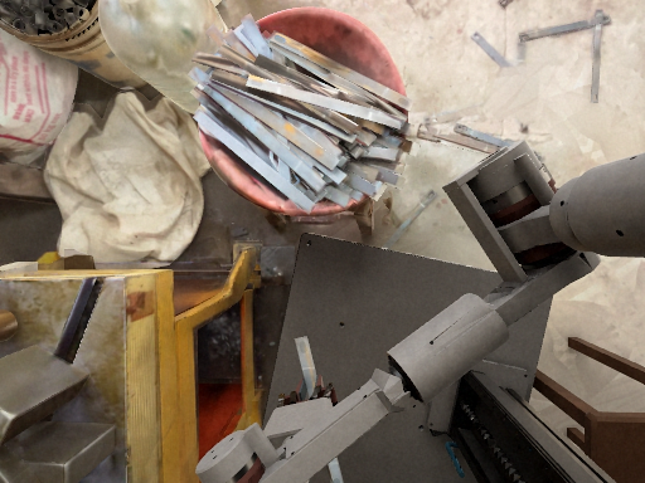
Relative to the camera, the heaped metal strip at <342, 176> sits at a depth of 26 in.
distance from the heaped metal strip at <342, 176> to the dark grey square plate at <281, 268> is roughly 19 in
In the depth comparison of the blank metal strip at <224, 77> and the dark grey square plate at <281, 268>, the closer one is the blank metal strip.
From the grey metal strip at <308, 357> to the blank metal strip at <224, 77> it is 20 in.
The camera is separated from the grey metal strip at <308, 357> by 25 in.
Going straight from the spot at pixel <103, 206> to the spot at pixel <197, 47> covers 25 in.
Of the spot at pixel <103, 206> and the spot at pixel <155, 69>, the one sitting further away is the spot at pixel <103, 206>.
